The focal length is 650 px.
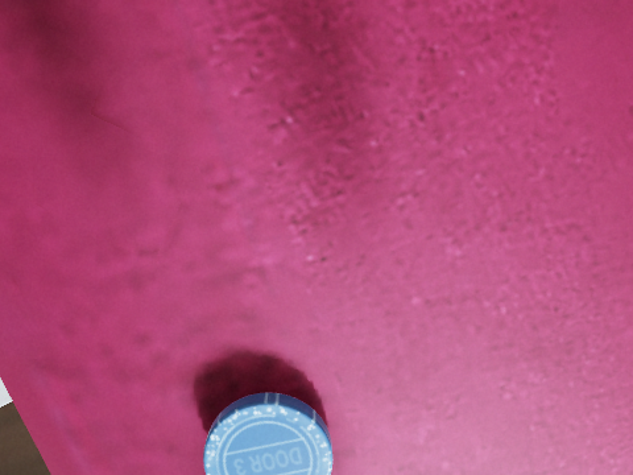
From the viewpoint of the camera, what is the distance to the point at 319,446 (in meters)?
0.14

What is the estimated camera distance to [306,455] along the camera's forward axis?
0.14 metres

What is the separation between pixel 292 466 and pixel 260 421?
0.01 m

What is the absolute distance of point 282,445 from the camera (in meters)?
0.14

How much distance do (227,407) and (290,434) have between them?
0.57 inches

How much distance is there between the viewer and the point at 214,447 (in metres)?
0.14

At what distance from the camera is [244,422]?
0.13m

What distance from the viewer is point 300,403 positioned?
0.14 m

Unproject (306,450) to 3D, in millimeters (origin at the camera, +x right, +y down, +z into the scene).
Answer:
(-2, 44, 136)

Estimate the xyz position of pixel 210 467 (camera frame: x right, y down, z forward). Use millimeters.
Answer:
(-22, 48, 137)

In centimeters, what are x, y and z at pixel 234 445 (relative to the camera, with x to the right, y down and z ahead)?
(-1.7, 4.3, 13.6)

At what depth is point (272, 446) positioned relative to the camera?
0.14 meters

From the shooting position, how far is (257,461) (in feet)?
0.45

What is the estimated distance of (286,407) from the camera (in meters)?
0.13
